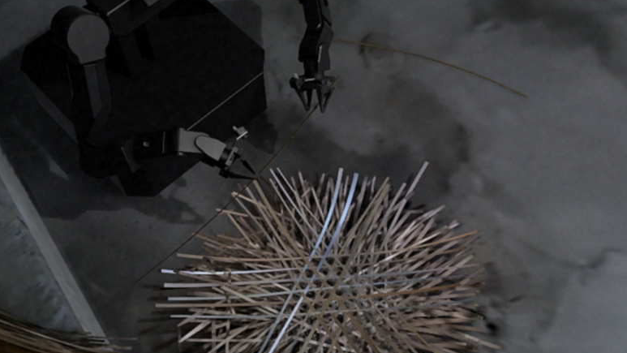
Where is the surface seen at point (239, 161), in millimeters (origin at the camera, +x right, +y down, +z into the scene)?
(-200, -39, 2252)

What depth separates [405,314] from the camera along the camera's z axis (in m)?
2.42

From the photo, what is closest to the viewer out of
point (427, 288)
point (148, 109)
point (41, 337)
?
point (41, 337)

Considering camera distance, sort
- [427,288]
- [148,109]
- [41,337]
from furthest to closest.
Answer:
[148,109], [427,288], [41,337]

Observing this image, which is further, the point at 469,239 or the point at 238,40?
the point at 238,40

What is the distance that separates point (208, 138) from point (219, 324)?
55.1cm

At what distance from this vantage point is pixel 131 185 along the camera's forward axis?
258.4 cm

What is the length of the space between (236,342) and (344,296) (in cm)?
34.2

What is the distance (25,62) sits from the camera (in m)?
2.64

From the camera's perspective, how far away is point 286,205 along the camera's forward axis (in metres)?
2.56

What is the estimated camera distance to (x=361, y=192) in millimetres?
2615

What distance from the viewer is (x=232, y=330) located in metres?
2.40

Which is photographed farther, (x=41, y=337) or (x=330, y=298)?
(x=330, y=298)

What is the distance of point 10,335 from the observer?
6.835ft

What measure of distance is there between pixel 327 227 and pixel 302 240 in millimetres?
85

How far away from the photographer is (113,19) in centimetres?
216.2

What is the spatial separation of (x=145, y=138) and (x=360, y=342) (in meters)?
0.83

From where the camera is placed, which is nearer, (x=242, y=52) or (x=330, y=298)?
(x=330, y=298)

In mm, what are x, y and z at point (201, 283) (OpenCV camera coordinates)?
(-326, 312, 2427)

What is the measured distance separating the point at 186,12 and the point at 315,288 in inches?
39.74

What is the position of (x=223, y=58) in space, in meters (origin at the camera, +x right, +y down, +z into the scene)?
(-0.286, -0.376, 2.646)

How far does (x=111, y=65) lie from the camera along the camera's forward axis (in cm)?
263.7

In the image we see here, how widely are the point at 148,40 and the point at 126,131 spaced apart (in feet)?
0.94
